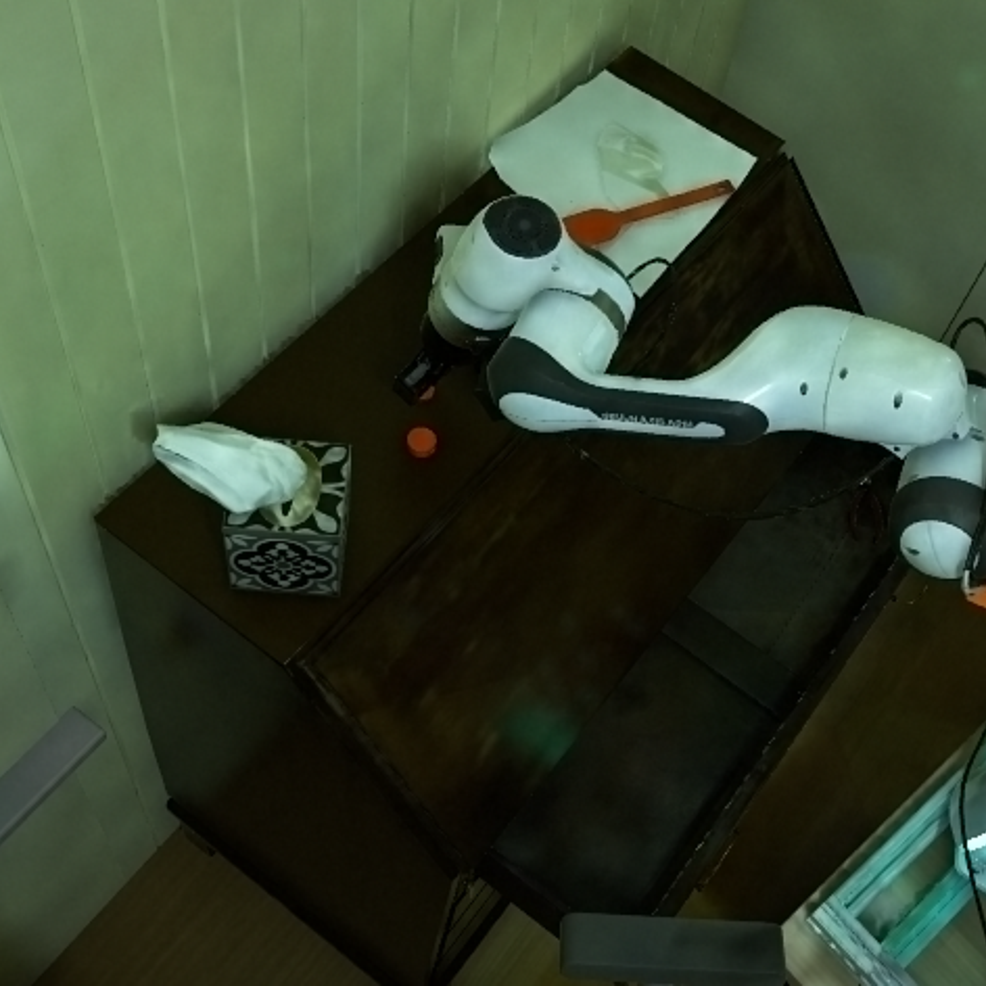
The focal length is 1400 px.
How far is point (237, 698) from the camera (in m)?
1.597
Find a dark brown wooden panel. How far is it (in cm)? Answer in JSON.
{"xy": [452, 627], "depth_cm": 154.5}
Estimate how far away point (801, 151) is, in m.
2.540
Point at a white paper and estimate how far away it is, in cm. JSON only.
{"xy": [531, 155], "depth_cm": 182.8}
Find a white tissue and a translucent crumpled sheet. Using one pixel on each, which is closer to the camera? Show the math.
White tissue: at (251, 483), depth: about 133.8 cm
Translucent crumpled sheet: at (623, 151), depth: about 185.1 cm
Compare the depths: 133.8 < 185.1
Closer: white tissue
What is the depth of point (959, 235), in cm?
241.9
